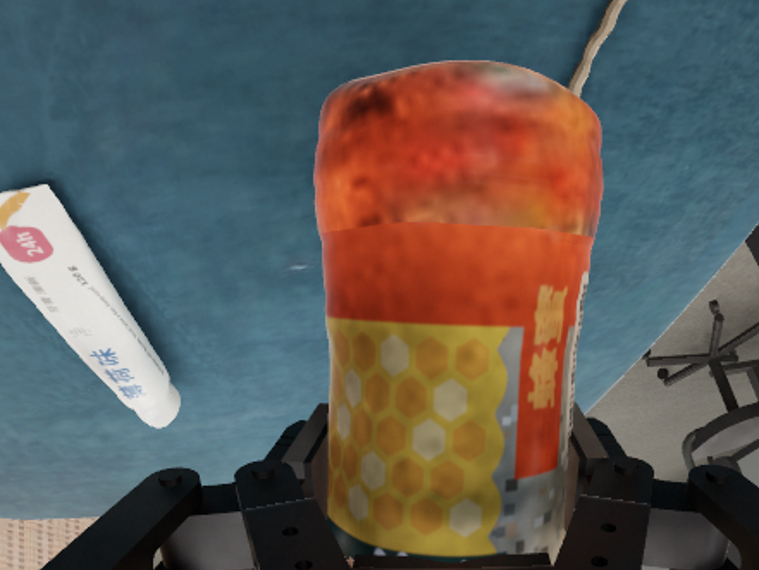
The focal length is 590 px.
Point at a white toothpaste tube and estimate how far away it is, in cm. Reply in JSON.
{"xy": [55, 272], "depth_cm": 22.8}
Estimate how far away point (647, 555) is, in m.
0.11
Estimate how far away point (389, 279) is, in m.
0.11
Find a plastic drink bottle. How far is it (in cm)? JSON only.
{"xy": [438, 476], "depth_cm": 11.2}
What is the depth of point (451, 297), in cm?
10.8
